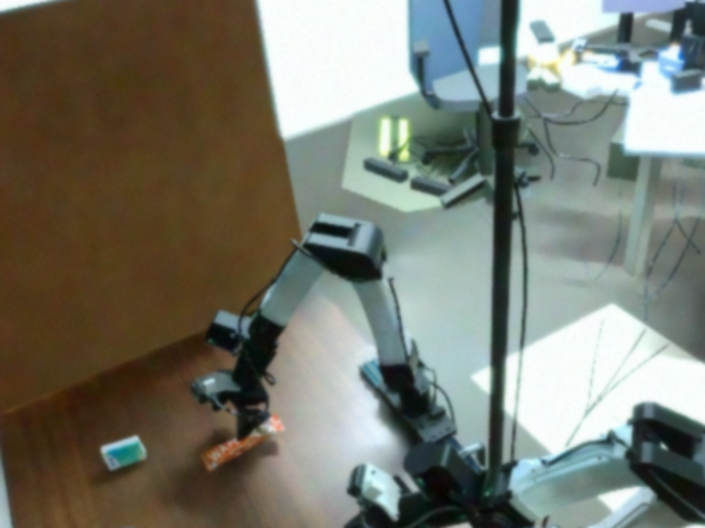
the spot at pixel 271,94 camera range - 5 feet
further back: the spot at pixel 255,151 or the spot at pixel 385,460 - the spot at pixel 255,151
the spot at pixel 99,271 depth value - 5 feet
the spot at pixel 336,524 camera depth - 4 feet
